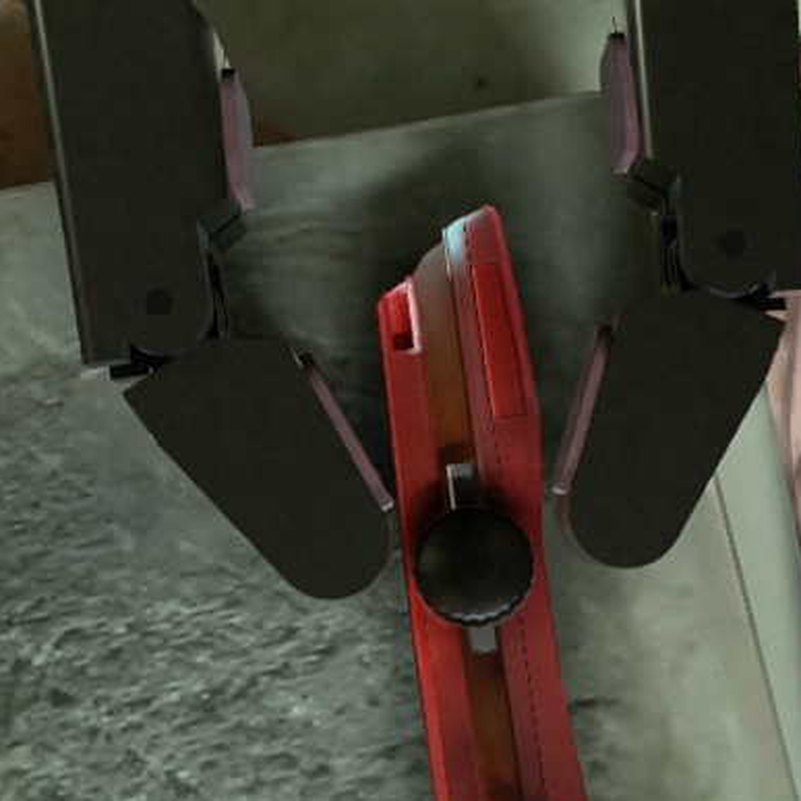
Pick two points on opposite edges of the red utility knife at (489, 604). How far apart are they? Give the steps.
Actual size ~ 2.6 cm
Endpoints: (410, 615), (550, 596)
Apparent size = sqrt((550 - 410)**2 + (615 - 596)**2) = 141 px
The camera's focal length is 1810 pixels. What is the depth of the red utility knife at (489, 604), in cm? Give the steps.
Distance from the camera = focal length * actual size / apparent size = 1810 * 2.6 / 141 = 33.4 cm
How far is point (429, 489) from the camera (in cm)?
34.4
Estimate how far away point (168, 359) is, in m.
0.325
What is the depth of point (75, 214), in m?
0.313
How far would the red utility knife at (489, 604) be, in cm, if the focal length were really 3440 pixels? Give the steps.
Distance from the camera = focal length * actual size / apparent size = 3440 * 2.6 / 141 = 63.4 cm
